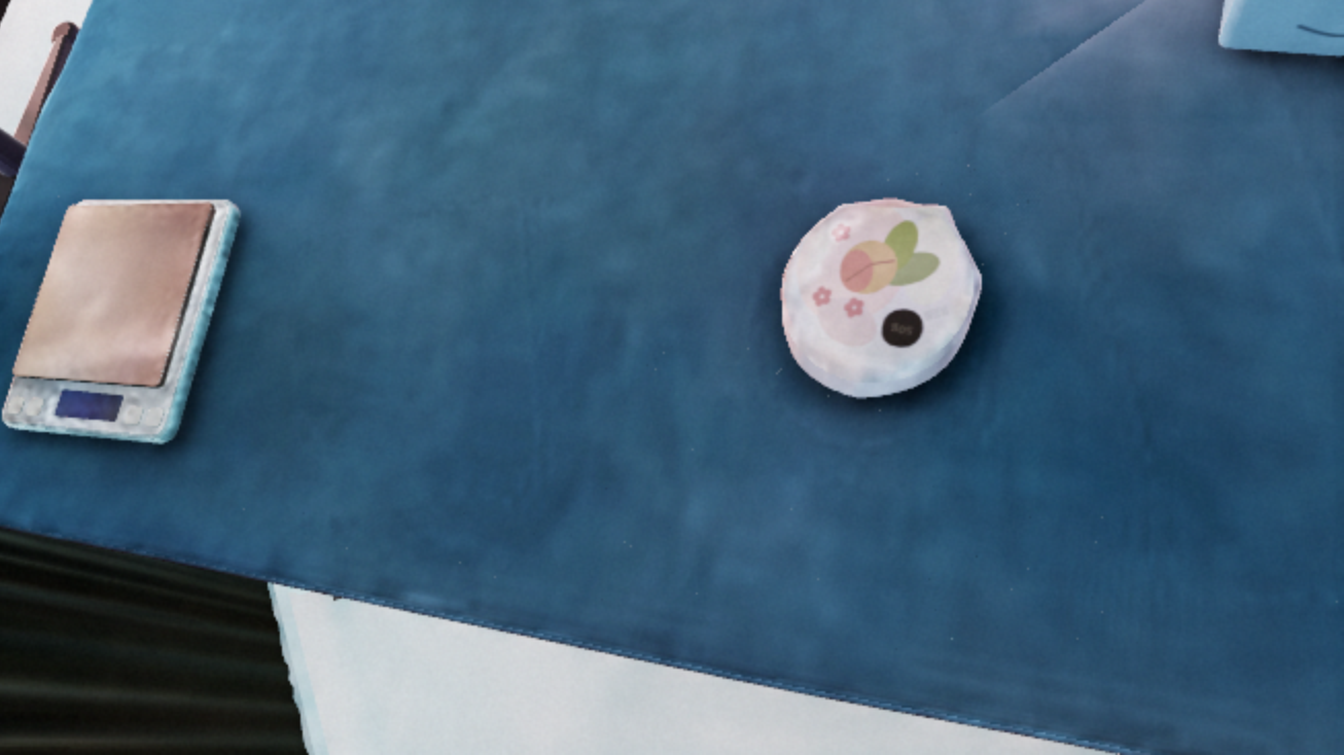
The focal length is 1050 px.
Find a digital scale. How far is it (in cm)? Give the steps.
Location: (128, 321)
Endpoints: (85, 435), (154, 199)
Span in the image = √((154 − 85)² + (435 − 199)²) = 246 px
True span ≈ 12.3 cm
Depth = focal length × true span / span in the image = 1050 × 12.3 / 246 = 52.5 cm
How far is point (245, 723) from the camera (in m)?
1.012
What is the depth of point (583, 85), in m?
0.497
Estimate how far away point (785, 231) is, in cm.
43.5
